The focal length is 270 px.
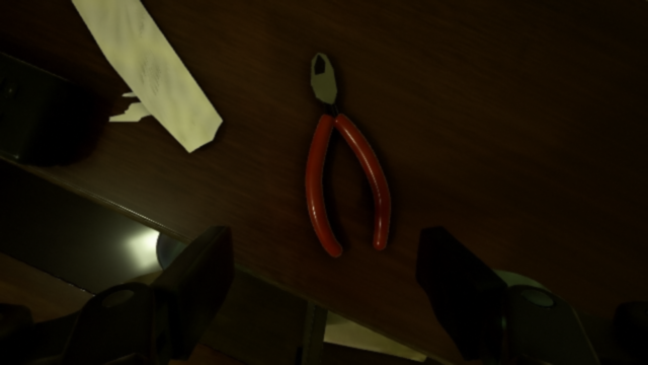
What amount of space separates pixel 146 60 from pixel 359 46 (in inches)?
5.25

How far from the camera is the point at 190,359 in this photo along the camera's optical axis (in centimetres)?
41.9

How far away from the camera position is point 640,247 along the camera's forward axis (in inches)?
6.80

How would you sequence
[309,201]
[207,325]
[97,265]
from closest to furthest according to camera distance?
1. [207,325]
2. [309,201]
3. [97,265]

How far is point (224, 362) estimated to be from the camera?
42.0cm

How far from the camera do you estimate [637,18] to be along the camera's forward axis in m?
0.175

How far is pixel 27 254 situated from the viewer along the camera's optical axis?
0.417 m

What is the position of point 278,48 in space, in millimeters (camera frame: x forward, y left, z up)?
(171, 29, 86)

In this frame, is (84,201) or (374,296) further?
(84,201)

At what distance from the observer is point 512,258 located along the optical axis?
17.1cm

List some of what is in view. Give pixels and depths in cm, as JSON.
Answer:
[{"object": "white tissue", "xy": [133, 45], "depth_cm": 16.4}, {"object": "red pliers", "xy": [372, 168], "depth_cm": 16.0}]

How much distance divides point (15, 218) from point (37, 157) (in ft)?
1.391

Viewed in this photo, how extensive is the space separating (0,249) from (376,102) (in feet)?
2.004

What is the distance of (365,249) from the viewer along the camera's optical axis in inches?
6.68

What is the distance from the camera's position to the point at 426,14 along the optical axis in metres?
0.173

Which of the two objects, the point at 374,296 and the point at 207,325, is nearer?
the point at 207,325

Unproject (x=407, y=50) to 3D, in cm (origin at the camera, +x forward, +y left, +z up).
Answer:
(17.2, -5.4, 8.5)

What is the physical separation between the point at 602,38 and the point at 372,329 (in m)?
0.242
